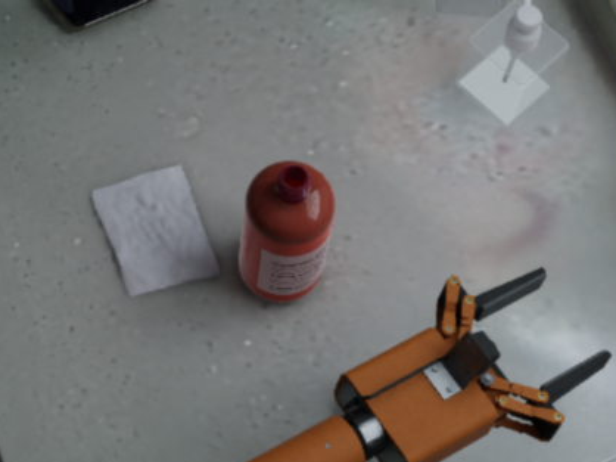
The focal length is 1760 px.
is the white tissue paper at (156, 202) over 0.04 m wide yes
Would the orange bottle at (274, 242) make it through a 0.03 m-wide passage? no
